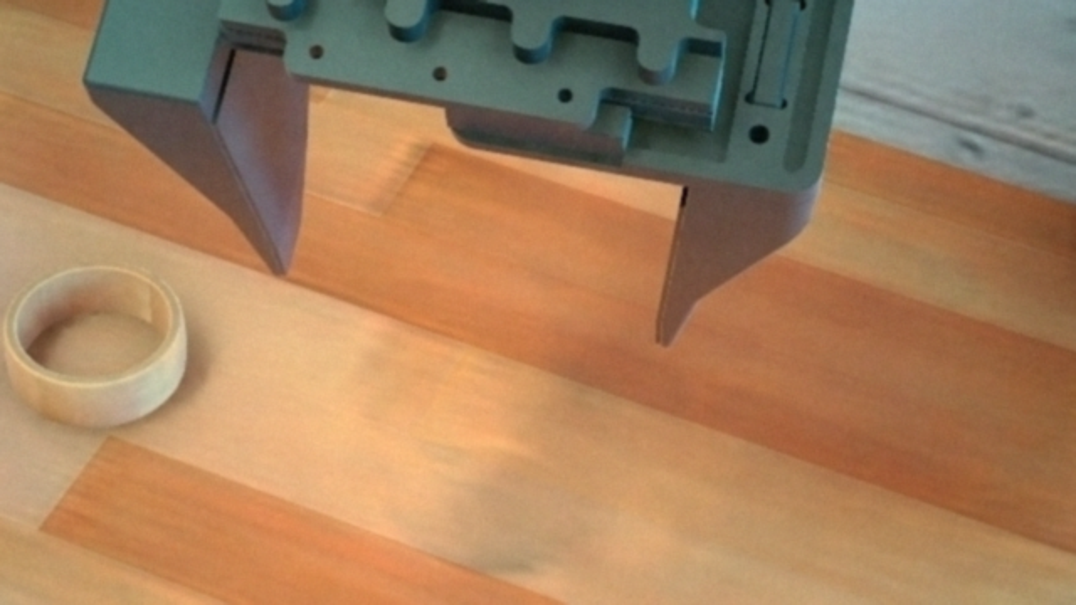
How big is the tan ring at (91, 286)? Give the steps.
Physical size ≈ 3.9 cm
Opposite edges: (5, 355), (184, 333)
Size in the image = √((184 - 5)² + (355 - 333)²) = 180 px
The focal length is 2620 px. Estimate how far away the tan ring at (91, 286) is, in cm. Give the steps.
Distance = focal length · physical size / size in the image = 2620 · 3.9 / 180 = 56.8 cm
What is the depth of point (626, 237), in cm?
63.1
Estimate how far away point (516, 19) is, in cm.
40.8
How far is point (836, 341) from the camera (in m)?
0.609
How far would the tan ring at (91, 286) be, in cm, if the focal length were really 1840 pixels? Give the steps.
Distance = focal length · physical size / size in the image = 1840 · 3.9 / 180 = 39.9 cm
